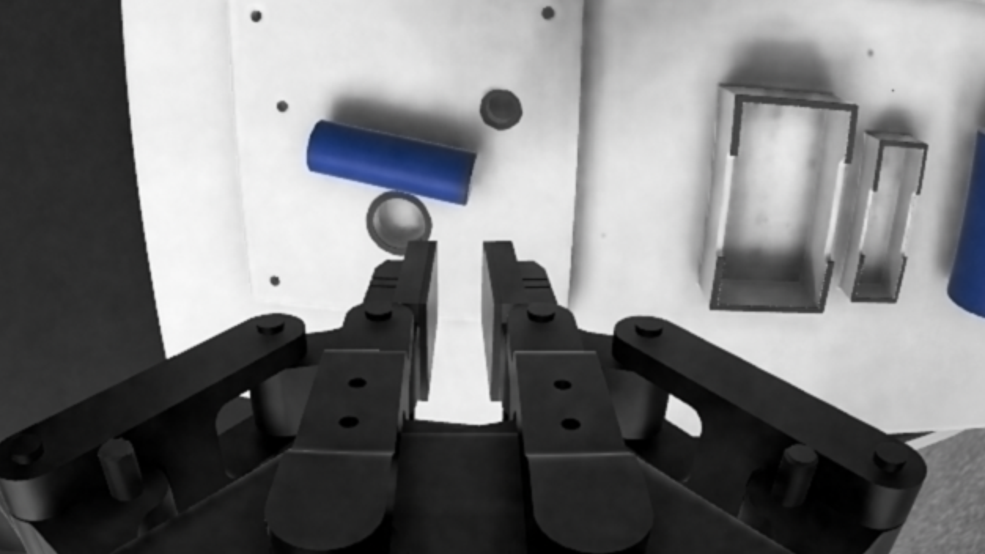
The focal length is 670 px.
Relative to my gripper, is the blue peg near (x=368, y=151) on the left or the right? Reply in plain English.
I'm going with left.
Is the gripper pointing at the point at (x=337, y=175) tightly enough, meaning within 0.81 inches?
Nope.
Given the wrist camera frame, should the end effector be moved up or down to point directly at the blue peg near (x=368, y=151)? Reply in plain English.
Move up in the image.
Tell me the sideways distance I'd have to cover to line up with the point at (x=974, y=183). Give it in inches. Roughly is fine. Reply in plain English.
Best guess: 7 inches to the right.
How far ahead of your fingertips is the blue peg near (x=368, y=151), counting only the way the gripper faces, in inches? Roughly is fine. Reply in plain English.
About 2 inches.
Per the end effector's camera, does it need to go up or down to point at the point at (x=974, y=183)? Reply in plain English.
Shift up, then it points at the point at (x=974, y=183).
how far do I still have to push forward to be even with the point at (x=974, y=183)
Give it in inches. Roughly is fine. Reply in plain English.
About 1 inch along the axis.
